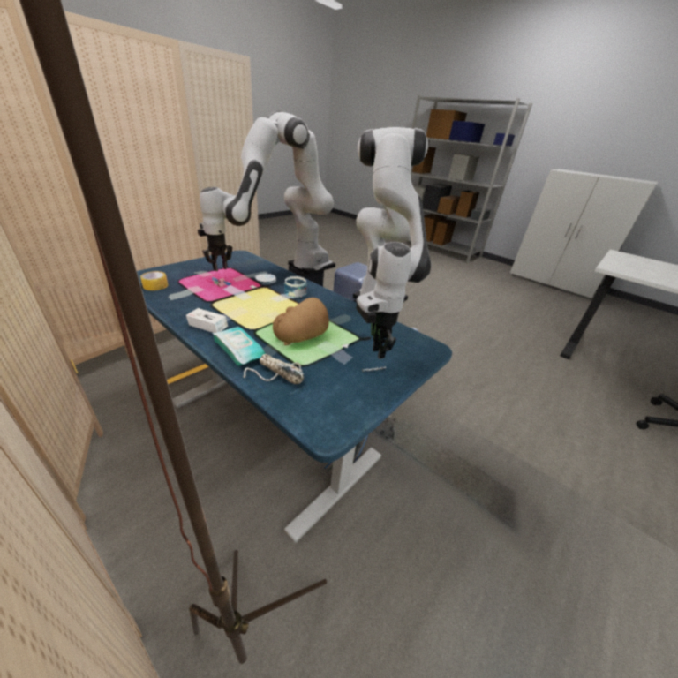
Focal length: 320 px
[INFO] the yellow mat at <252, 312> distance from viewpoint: 1.3 metres.
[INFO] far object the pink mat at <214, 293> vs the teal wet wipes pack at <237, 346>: The pink mat.
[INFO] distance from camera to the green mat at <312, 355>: 1.1 metres.
